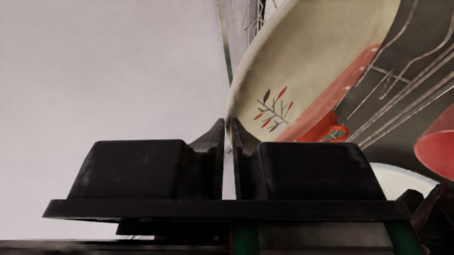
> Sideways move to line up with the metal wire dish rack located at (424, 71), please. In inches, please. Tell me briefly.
Just about 9.5 inches right.
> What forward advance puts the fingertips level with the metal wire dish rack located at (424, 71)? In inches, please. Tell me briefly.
About 3.3 inches.
